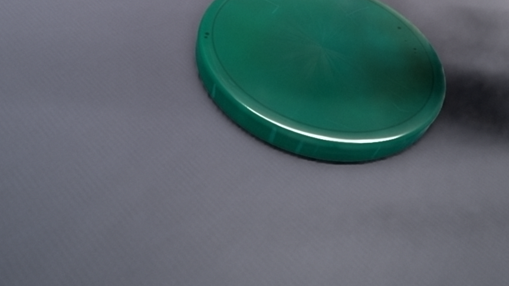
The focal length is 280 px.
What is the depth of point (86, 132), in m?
0.078
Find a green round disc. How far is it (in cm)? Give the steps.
Pixel: (273, 65)
Opposite edges: (198, 28), (440, 109)
Span in the image = √((440 - 198)² + (109 - 28)²) = 255 px
Real span ≈ 8.1 cm
Distance = focal length × real span / span in the image = 280 × 8.1 / 255 = 8.9 cm
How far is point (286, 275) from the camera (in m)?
0.064
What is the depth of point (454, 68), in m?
0.112
